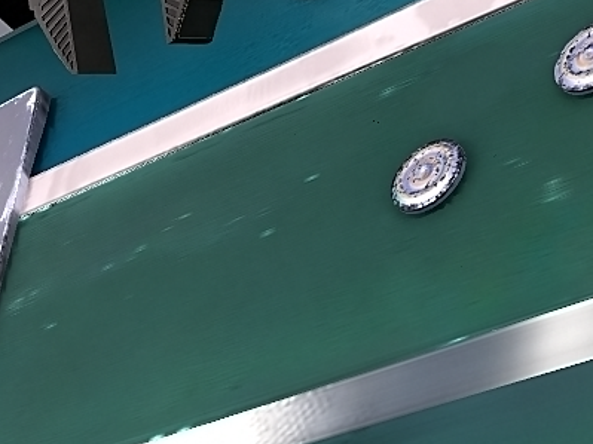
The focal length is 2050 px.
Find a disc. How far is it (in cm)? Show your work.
Location: (431, 167)
Edge pixels: (397, 207), (459, 145)
Size in the image = √((459 - 397)² + (207 - 145)²) = 88 px
True size ≈ 4.7 cm
Distance = focal length · true size / size in the image = 2050 · 4.7 / 88 = 109.5 cm
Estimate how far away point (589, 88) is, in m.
1.055
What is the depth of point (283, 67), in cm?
128.6
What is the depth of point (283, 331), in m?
1.127
